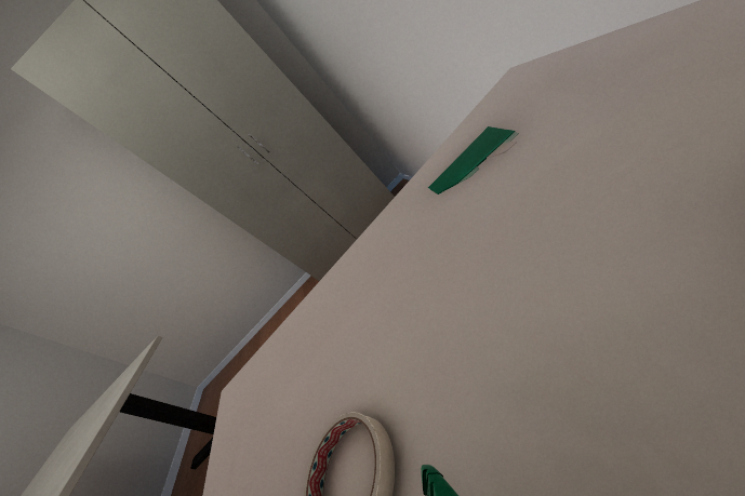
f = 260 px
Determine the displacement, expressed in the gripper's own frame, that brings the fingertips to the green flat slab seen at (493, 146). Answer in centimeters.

15.5 cm to the right, then 31.3 cm up, then 23.0 cm forward.

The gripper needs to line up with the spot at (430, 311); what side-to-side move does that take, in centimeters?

4.0 cm to the right.

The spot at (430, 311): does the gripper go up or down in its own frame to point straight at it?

Up.

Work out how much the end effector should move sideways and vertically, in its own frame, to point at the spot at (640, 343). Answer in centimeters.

15.3 cm to the right, then 6.7 cm up.

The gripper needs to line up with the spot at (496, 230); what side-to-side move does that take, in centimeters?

11.7 cm to the right.

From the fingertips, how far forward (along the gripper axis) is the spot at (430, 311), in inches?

~5.5 in.

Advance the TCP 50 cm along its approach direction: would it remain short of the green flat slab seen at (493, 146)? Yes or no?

No.

